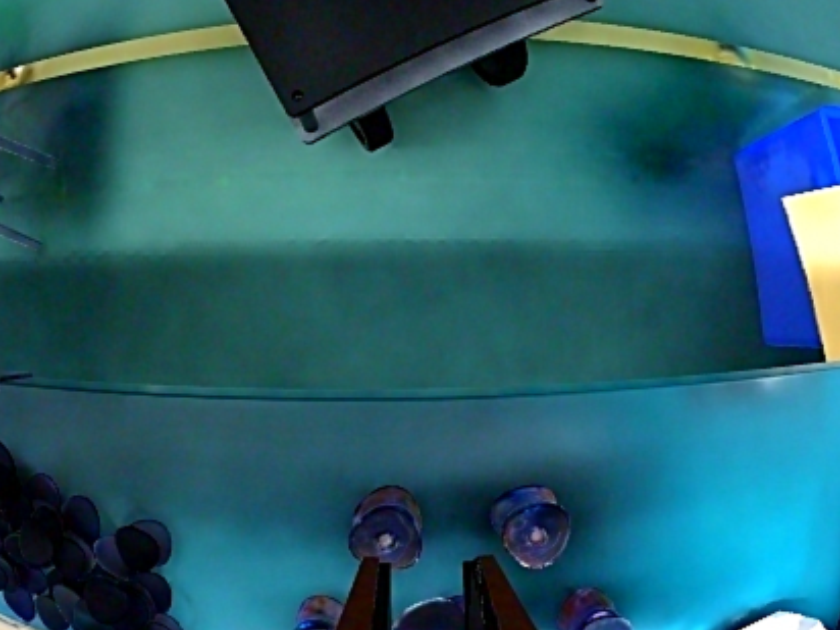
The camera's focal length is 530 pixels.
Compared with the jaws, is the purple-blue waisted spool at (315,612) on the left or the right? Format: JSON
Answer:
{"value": "left"}
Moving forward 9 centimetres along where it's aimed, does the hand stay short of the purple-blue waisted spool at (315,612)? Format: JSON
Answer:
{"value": false}
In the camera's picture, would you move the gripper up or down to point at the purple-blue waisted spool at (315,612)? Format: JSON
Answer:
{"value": "down"}
